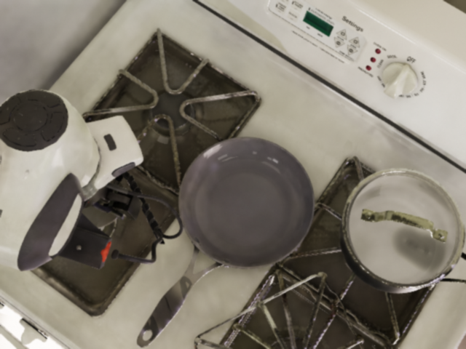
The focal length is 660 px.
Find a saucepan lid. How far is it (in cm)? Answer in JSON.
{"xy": [397, 246], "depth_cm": 89.8}
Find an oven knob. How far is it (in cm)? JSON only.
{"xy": [396, 84], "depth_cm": 87.0}
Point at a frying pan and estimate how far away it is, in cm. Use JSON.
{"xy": [252, 190], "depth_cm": 105.1}
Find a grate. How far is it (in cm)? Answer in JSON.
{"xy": [334, 311], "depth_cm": 96.9}
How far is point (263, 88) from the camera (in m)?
1.108
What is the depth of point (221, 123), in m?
1.111
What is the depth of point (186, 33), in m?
1.135
